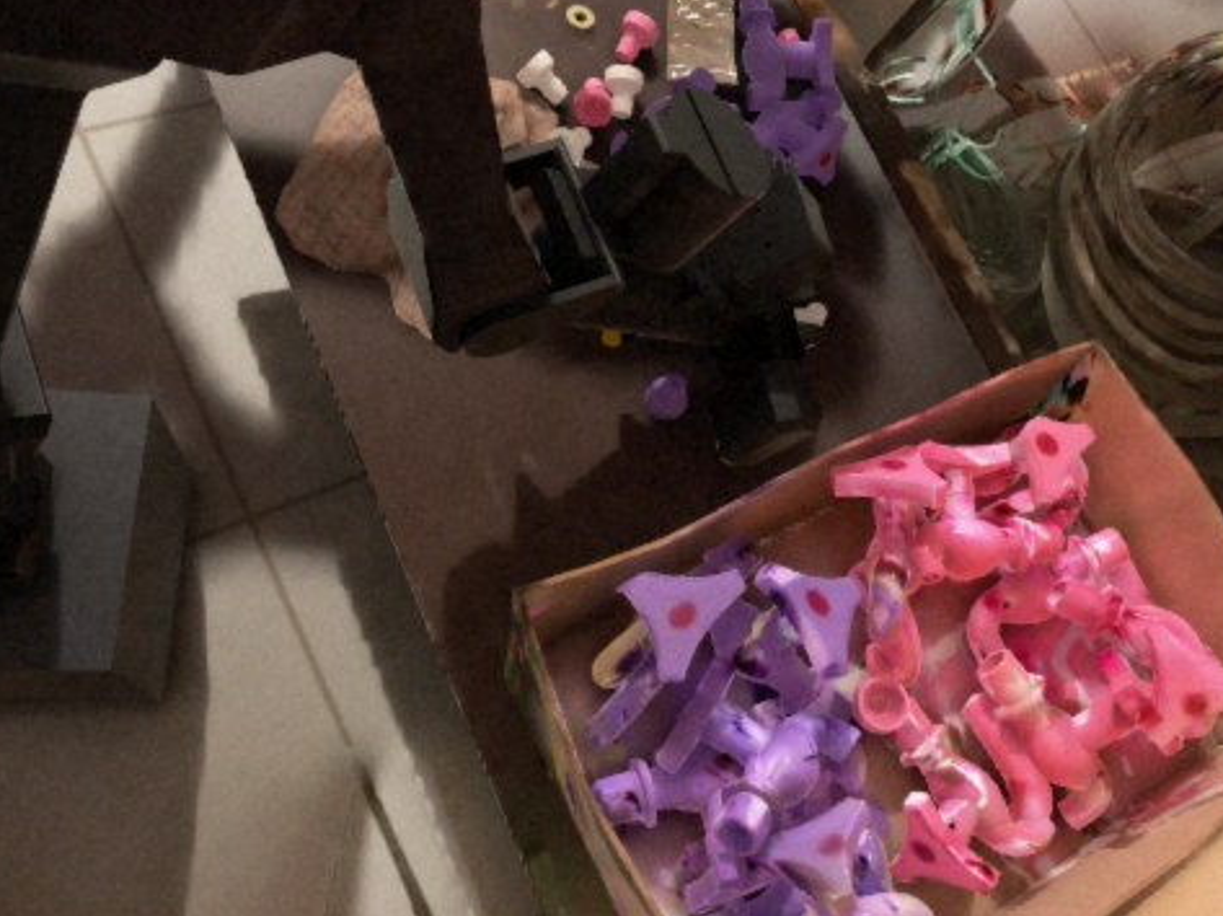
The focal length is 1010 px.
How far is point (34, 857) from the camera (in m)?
0.54
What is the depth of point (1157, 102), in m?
0.83
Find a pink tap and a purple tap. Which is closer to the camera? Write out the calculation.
Pink tap: at (945, 542), depth ≈ 45.0 cm
Purple tap: at (756, 816), depth ≈ 37.4 cm
Comparison: 37.4 < 45.0
Closer to the camera: purple tap
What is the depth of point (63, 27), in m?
0.20
